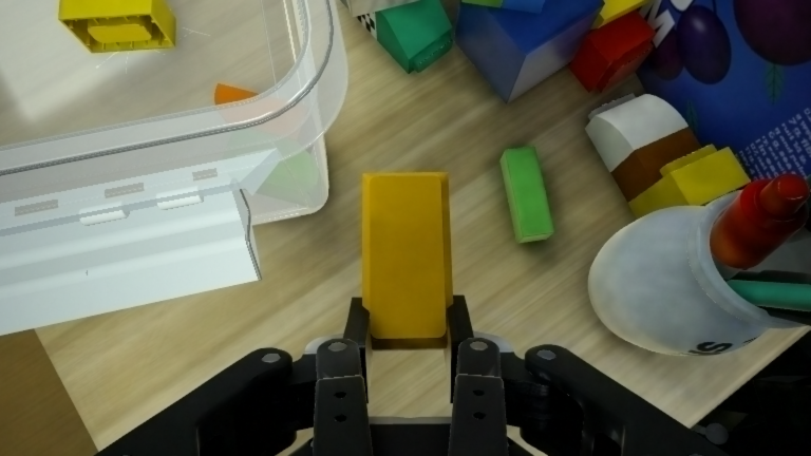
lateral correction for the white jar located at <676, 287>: right 10.1 cm
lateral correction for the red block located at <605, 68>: right 10.4 cm
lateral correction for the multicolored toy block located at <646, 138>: right 11.9 cm
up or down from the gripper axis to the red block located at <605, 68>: up
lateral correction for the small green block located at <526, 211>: right 6.1 cm
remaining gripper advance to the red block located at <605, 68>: 11.2 cm
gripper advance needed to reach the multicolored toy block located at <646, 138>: 8.6 cm
